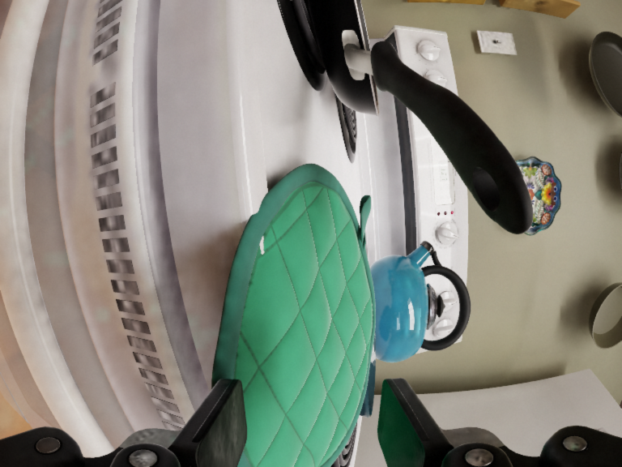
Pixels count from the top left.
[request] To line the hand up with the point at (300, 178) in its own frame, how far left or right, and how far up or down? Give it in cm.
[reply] 0.5 cm left, 8.1 cm up
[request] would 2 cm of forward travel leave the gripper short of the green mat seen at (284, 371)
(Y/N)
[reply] Y
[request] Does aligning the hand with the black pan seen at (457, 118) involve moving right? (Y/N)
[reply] Y
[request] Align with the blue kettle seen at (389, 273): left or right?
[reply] Right
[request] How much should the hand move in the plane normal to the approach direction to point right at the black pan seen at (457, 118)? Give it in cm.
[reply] 6.0 cm right, 10.0 cm up
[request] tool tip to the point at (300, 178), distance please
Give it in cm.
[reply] ~9.7 cm
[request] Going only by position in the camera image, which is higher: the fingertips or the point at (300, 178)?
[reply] The point at (300, 178)
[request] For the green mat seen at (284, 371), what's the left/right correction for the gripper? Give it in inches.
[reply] 0.4 in left
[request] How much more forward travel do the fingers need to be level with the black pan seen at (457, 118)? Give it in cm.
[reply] ~2.1 cm
